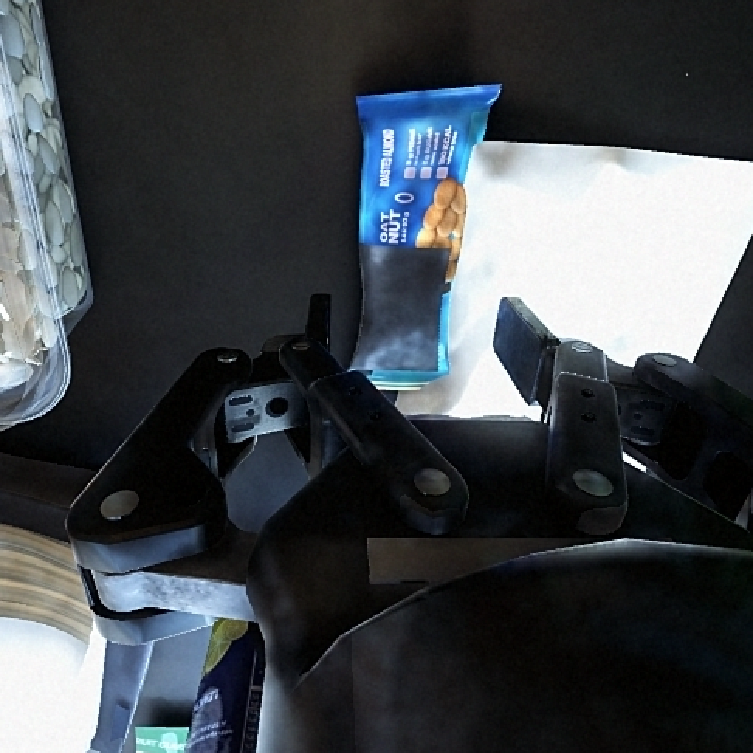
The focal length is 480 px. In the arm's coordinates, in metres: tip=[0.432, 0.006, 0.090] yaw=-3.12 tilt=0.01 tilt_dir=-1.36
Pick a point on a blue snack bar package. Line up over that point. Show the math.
Blue snack bar package: at (395, 326)
Spot straight below the gripper: (399, 281)
Error right in the image: about 0.001 m
Error up in the image: about -0.022 m
Image right, in the arm's axes = (cos(yaw), sin(yaw)) = (cos(-3.12), sin(-3.12)) = (-1.000, -0.022)
Image up, in the arm's axes = (-sin(yaw), cos(yaw)) = (0.022, -1.000)
Move = error right * image right + error up * image up = 0.001 * (-1.000, -0.022) + (-0.022) * (0.022, -1.000) = (-0.001, 0.022) m
New position = tip + move = (0.432, 0.006) + (-0.001, 0.022) = (0.431, 0.028) m
Distance to move = sqrt((-0.001)^2 + 0.022^2) = 0.022 m
Already lined up (within 0.02 m)? 0.022 >= 0.02, so no
